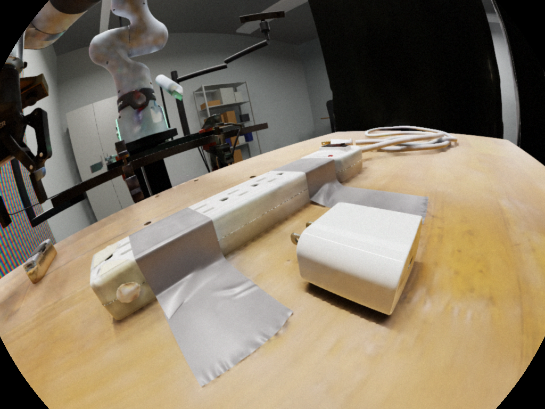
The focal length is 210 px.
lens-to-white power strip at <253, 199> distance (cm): 13
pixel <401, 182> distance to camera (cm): 17
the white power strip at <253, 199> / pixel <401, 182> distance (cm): 14
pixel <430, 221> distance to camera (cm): 11
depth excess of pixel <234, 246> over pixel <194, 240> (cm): 2
